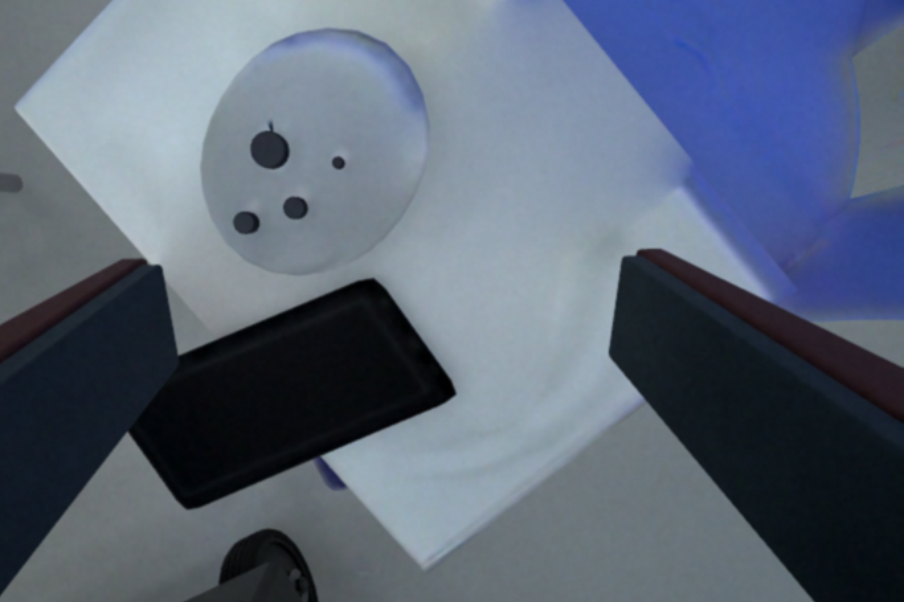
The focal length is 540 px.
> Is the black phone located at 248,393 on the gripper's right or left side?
left
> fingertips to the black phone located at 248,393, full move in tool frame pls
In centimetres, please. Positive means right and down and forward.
(-6.3, 8.7, 10.5)
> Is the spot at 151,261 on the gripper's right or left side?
left
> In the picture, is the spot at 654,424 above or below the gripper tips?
Below.
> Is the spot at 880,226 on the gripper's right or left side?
right
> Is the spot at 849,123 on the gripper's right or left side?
right
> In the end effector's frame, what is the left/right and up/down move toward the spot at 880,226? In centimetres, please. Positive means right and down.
(24.3, 2.6)
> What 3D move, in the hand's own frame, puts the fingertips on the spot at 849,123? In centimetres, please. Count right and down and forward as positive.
(24.8, -2.1, 20.1)
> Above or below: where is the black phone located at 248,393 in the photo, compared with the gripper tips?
Below.
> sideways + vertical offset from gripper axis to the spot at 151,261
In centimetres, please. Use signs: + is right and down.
(-10.8, 3.4)
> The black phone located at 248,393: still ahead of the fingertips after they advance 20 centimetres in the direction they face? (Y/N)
N.
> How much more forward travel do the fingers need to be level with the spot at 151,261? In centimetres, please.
13.1
